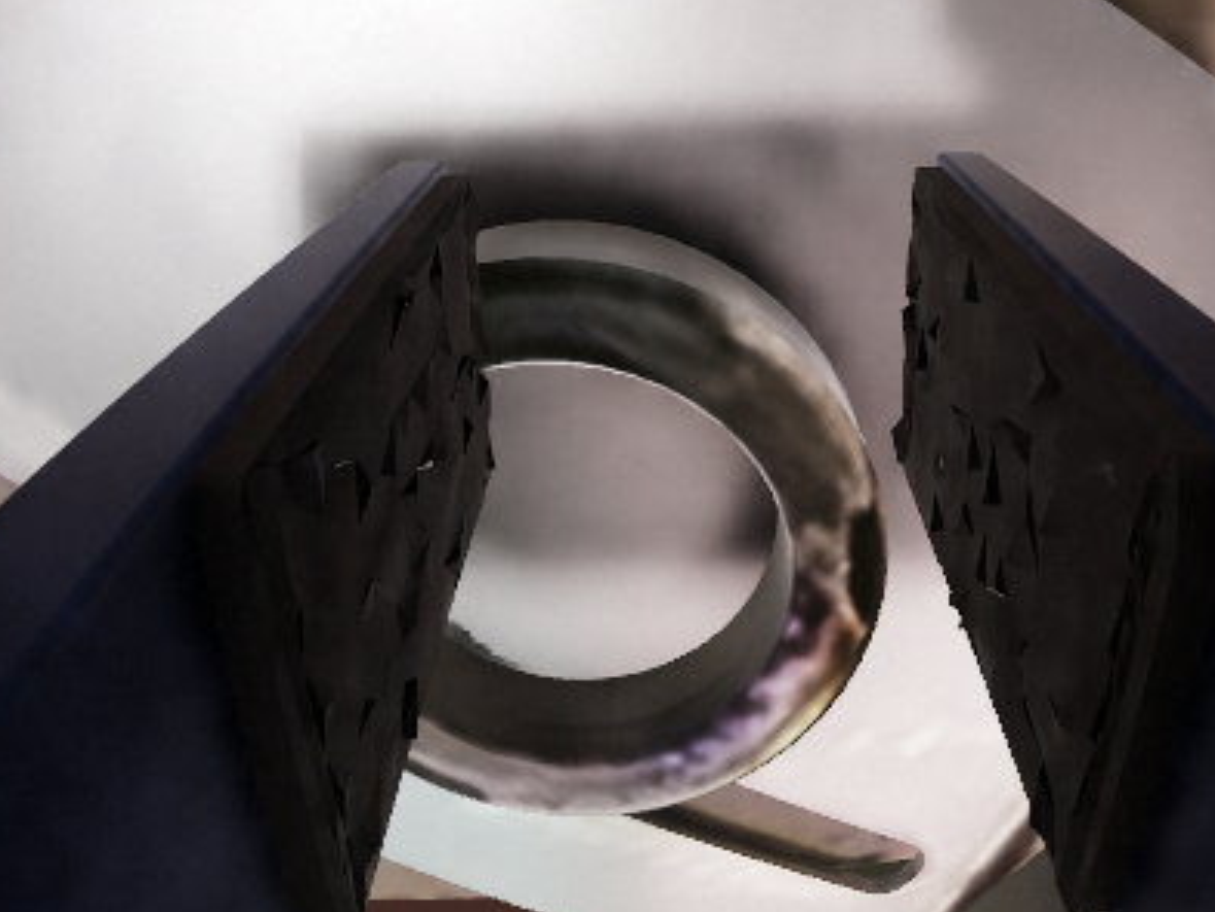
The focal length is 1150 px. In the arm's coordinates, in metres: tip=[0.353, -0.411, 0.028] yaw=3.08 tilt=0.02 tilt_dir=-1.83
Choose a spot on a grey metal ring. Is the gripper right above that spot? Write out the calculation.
Grey metal ring: at (632, 746)
Spot straight below the gripper: (688, 227)
Offset right in the image ≈ -0.007 m
Offset up in the image ≈ -0.056 m
Image right, in the arm's axes = (cos(yaw), sin(yaw)) = (cos(3.08), sin(3.08)) = (-0.998, 0.062)
Image up, in the arm's axes = (-sin(yaw), cos(yaw)) = (-0.062, -0.998)
Move = offset right · image right + offset up · image up = -0.007 · (-0.998, 0.062) + (-0.056) · (-0.062, -0.998) = (0.010, 0.055) m
Goal = tip + move = (0.353, -0.411) + (0.010, 0.055) = (0.363, -0.356) m
Length of the move = √(0.010² + 0.055²) = 0.056 m
Lined up (within 0.02 m)? 0.056 ≥ 0.02, so no
